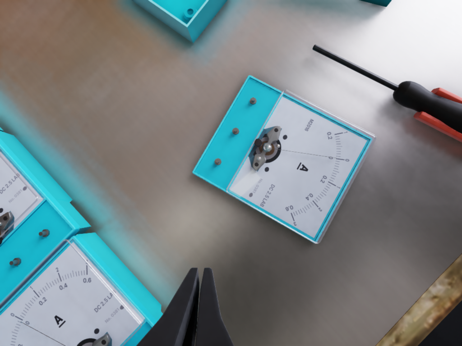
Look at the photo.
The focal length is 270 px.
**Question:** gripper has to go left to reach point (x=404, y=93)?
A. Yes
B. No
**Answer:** B. No

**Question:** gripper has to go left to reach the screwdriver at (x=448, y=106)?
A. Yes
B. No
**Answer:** B. No

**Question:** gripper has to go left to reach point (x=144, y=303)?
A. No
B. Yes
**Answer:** B. Yes

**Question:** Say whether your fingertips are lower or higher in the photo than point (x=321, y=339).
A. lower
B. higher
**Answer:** B. higher

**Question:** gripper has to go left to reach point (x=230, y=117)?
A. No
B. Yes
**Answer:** A. No

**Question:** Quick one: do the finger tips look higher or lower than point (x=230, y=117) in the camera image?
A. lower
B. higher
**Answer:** A. lower

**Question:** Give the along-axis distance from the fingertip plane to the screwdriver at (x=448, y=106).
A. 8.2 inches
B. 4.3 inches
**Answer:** B. 4.3 inches

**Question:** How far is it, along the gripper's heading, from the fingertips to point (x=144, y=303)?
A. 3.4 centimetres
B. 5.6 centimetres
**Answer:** A. 3.4 centimetres

